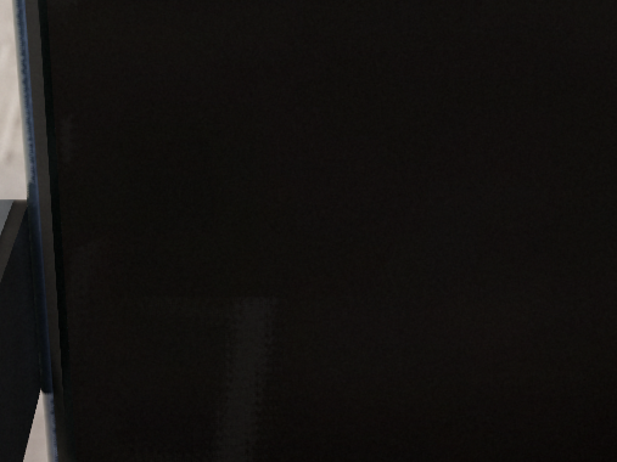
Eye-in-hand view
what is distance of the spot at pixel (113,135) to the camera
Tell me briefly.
Approximately 11 cm.

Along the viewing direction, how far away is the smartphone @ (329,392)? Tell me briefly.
Close to 13 cm.

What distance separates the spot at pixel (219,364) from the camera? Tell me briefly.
The spot at pixel (219,364) sits about 13 cm away.

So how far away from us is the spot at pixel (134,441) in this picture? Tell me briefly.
Depth: 13 cm.

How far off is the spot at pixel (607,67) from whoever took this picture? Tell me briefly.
It's about 11 cm away.

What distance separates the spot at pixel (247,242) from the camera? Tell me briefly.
I'd estimate 12 cm.

